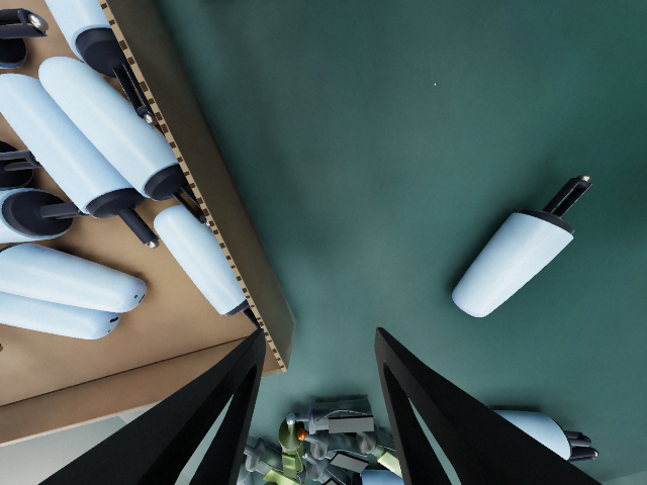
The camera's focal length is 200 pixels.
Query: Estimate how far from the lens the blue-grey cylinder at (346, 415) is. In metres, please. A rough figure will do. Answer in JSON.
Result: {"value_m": 0.23}
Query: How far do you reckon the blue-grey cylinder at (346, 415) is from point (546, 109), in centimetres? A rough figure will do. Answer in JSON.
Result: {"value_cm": 34}
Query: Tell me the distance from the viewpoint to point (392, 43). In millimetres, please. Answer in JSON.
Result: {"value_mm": 147}
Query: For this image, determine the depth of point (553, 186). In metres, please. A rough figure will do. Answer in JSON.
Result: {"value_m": 0.17}
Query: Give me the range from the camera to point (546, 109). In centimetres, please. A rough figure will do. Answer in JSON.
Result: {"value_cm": 16}
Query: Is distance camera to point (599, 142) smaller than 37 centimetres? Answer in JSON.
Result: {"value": true}
